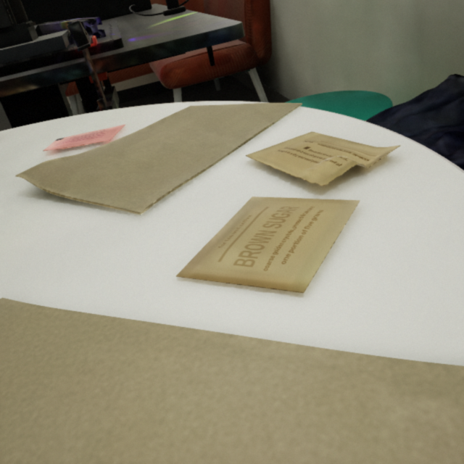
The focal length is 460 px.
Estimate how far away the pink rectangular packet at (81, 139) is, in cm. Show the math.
Real span ≈ 5.7 cm
Endpoints: (47, 147), (118, 132)
Span in pixels = √((118 - 47)² + (147 - 132)²) = 73 px
Distance = focal length · real span / span in pixels = 460 · 5.7 / 73 = 35.9 cm
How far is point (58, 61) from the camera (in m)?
0.58
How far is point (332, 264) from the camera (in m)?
0.16
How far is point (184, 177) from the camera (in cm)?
25.3
